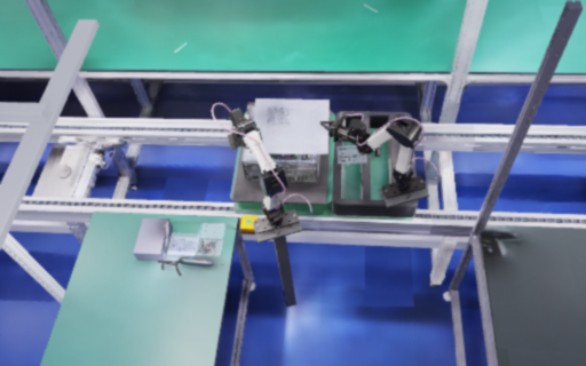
(1) From the camera, how far is the plastic screw tray @ [362, 159]? In cm, please. Format: JSON
Solution: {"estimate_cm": 266}
(2) What distance is there between the plastic screw tray @ [362, 159] and the grey case side panel @ [307, 120]? In cm, please. Format: JSON
Solution: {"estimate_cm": 36}
(3) Distance of the grey case side panel @ [307, 120] from the lens? In cm, please. Format: JSON
Solution: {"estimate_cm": 252}
(4) Measure the straight-line distance from the green pallet board @ [330, 175] to the dark grey parts holder @ [337, 206]. In cm, please. Format: JSON
Solution: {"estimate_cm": 17}
(5) If I'm looking through this camera, how far away is the dark grey parts holder @ [337, 206]? In cm, please. Format: JSON
Solution: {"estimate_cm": 255}
(6) Say the depth of the spot at pixel [387, 119]. In cm, please. Format: JSON
Solution: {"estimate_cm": 285}
(7) Between the spot at pixel [387, 119] and the spot at pixel [401, 207], what's the distance? In cm, please. Format: JSON
Solution: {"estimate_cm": 57}
